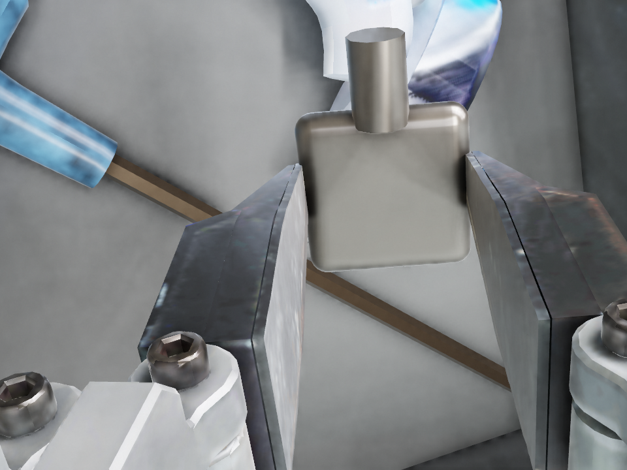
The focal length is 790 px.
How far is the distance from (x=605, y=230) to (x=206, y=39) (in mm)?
198

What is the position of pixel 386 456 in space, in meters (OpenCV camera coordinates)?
(0.033, 0.101, 0.356)

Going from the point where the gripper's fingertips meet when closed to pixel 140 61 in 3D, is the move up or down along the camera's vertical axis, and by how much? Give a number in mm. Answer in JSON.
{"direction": "up", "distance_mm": 47}

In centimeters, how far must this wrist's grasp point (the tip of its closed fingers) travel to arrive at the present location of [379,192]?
0.6

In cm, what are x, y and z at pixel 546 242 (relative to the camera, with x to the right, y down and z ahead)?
(2.6, 0.1, 8.7)

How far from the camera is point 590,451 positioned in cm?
6.9

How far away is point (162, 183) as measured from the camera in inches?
10.64

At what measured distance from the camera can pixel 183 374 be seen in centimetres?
6.8

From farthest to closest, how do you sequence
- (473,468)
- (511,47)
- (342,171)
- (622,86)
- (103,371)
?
1. (473,468)
2. (103,371)
3. (511,47)
4. (622,86)
5. (342,171)

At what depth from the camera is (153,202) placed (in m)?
0.284

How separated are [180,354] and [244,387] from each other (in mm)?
13

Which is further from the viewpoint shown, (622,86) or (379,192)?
(622,86)

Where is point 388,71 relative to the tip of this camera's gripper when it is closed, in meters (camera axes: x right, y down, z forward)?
(-0.001, -0.014, -0.017)

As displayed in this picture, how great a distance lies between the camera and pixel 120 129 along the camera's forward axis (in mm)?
270

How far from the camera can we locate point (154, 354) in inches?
2.70

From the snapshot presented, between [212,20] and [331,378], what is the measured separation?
15.5cm

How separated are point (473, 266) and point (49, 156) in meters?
0.168

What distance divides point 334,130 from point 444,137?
1.7 cm

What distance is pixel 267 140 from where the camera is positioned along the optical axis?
281mm

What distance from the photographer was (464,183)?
0.417 ft

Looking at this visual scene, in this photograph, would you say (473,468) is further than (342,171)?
Yes

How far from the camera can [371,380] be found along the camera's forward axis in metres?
0.336

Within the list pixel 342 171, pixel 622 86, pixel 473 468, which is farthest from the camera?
pixel 473 468

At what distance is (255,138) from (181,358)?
0.217 meters

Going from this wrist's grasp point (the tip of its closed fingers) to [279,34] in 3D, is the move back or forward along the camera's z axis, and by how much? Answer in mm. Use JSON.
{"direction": "forward", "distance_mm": 133}

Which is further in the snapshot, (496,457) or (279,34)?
(496,457)

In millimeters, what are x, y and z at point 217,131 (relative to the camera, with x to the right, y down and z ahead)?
(-34, -36, 276)
